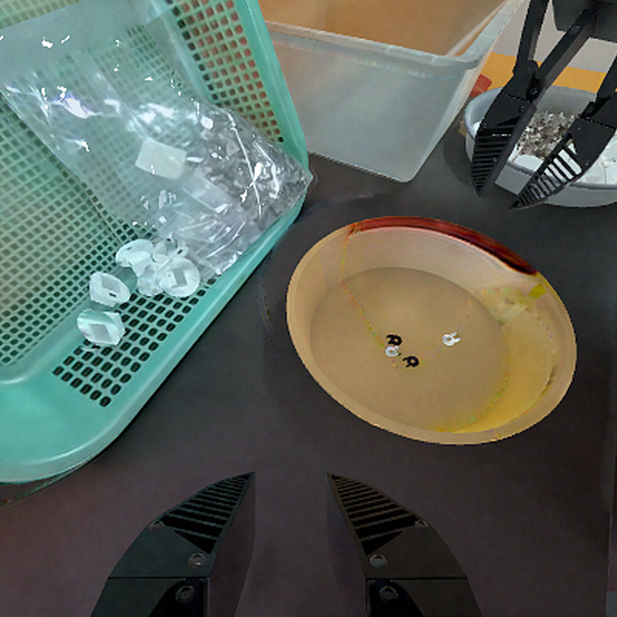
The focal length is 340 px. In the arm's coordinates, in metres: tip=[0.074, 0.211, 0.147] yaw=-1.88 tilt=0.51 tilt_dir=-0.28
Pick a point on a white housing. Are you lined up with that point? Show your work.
White housing: pixel (173, 281)
Spot straight below the gripper: (294, 523)
Gap right in the image ≈ -0.115 m
Gap up in the image ≈ 0.191 m
Image right, in the arm's axes = (cos(yaw), sin(yaw)) = (cos(-1.88), sin(-1.88)) = (-0.304, -0.953)
Image up, in the arm's axes = (-sin(yaw), cos(yaw)) = (0.953, -0.304)
Move = gap right × image right + gap up × image up = -0.115 × (-0.304, -0.953) + 0.191 × (0.953, -0.304) = (0.217, 0.052) m
Goal = tip + move = (0.074, 0.211) + (0.217, 0.052) = (0.291, 0.263) m
Length of the move = √(0.217² + 0.052²) = 0.223 m
Lined up (within 0.02 m)? 0.223 ≥ 0.02, so no
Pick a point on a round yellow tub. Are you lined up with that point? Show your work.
Round yellow tub: pixel (333, 332)
Spot straight below the gripper: (294, 523)
Gap right in the image ≈ 0.033 m
Gap up in the image ≈ 0.142 m
Image right, in the arm's axes = (cos(yaw), sin(yaw)) = (cos(-1.88), sin(-1.88)) = (-0.304, -0.953)
Image up, in the arm's axes = (-sin(yaw), cos(yaw)) = (0.953, -0.304)
Move = gap right × image right + gap up × image up = 0.033 × (-0.304, -0.953) + 0.142 × (0.953, -0.304) = (0.125, -0.075) m
Goal = tip + move = (0.074, 0.211) + (0.125, -0.075) = (0.199, 0.136) m
Length of the move = √(0.125² + (-0.075)²) = 0.146 m
Lined up (within 0.02 m)? 0.146 ≥ 0.02, so no
